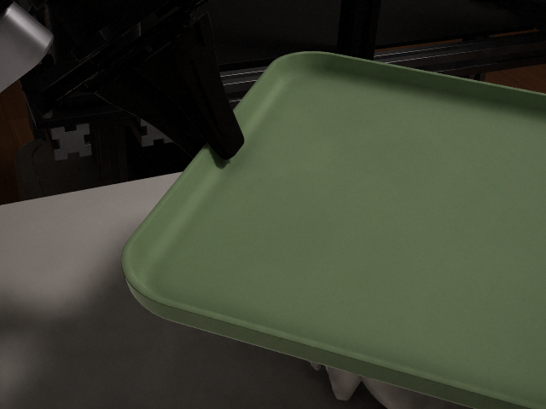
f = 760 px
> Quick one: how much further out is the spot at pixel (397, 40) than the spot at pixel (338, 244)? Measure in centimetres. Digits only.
49.6
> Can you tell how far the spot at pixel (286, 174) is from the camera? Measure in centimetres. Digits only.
41.4
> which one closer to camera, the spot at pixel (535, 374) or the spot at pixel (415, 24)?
spot at pixel (535, 374)
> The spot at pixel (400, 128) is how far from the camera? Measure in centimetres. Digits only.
46.1
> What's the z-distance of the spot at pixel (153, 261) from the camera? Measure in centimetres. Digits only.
34.8
